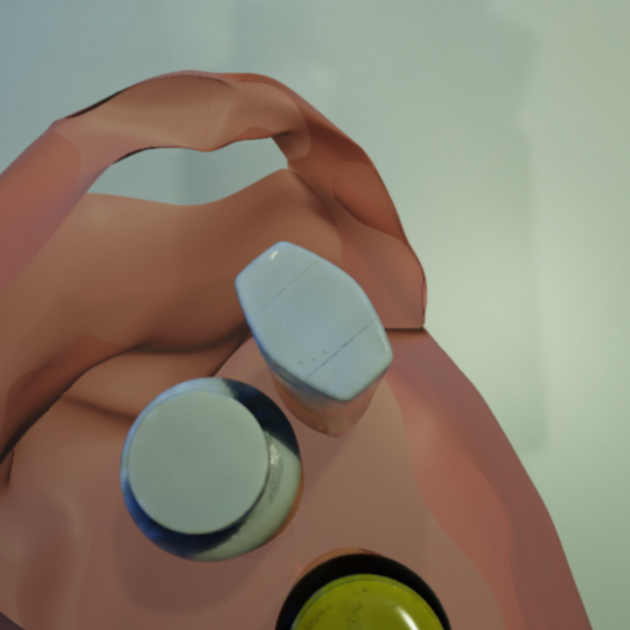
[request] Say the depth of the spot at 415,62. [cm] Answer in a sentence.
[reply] Measured from the camera, the spot at 415,62 is 36.6 cm away.
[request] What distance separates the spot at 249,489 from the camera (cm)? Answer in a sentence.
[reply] Seen from the camera, the spot at 249,489 lies at a depth of 22.0 cm.
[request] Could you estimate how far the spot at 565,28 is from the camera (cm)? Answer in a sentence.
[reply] From where the picture was taken, the spot at 565,28 is about 37.0 cm away.
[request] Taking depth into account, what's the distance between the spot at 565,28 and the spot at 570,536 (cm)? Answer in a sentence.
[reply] The vector from the spot at 565,28 to the spot at 570,536 has a length of 22.5 cm.
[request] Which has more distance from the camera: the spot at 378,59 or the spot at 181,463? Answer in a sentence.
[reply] Between the spot at 378,59 and the spot at 181,463, the one that lies farther from the camera is the spot at 378,59.
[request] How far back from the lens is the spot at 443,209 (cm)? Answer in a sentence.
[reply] Along the camera's viewing axis, the spot at 443,209 is 34.8 cm out.
